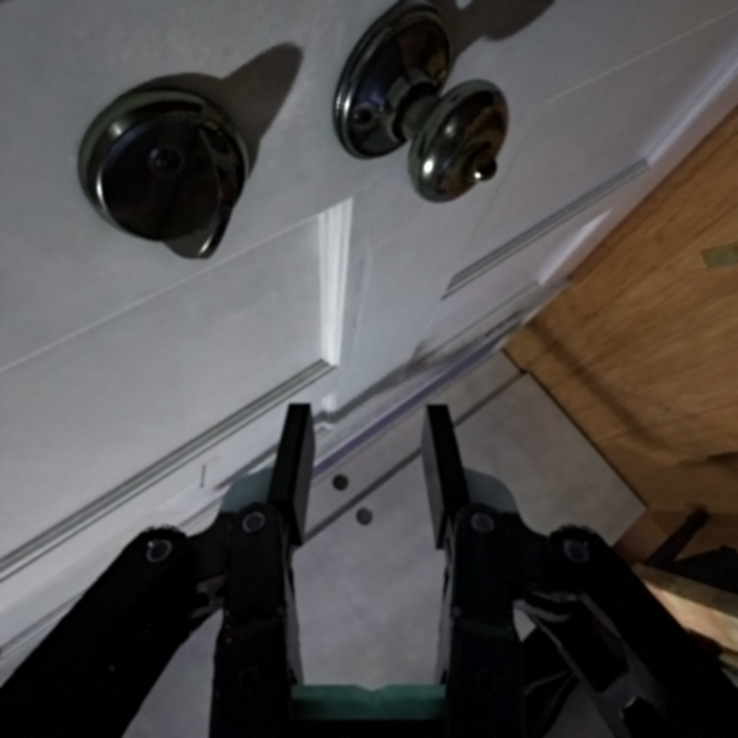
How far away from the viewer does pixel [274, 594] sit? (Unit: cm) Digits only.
7.5
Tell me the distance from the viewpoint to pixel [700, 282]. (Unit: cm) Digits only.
87.9
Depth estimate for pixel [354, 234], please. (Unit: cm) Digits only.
27.3
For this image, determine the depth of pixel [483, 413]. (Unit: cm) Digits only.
159.5
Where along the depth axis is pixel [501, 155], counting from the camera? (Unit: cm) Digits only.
31.4
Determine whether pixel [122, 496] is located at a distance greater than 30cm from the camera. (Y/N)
Y
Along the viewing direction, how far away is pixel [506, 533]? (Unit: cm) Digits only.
8.5
